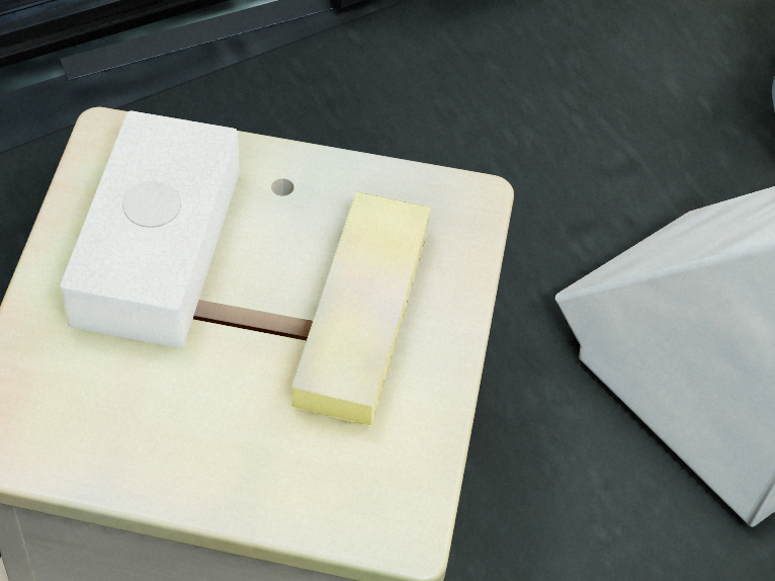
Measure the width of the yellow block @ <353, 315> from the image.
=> about 2.6 centimeters
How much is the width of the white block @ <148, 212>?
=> about 4.1 centimeters
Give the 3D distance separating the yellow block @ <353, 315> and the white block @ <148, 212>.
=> about 7.1 centimeters
